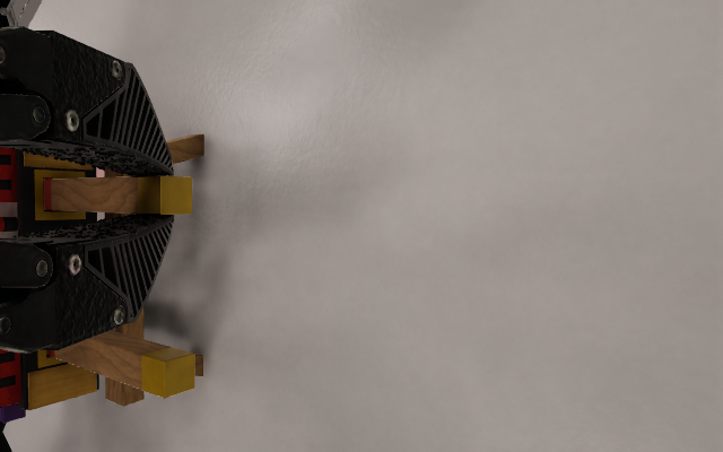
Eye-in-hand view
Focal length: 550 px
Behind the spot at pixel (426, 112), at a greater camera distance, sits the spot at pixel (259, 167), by 2.3 inches.
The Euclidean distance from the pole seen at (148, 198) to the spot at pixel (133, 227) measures 0.7 inches.
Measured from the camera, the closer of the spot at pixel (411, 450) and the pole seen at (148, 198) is the pole seen at (148, 198).
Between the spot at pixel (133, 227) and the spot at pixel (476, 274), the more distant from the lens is the spot at pixel (476, 274).
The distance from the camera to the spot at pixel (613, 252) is 7.2 inches.
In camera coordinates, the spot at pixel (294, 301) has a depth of 10.6 inches.
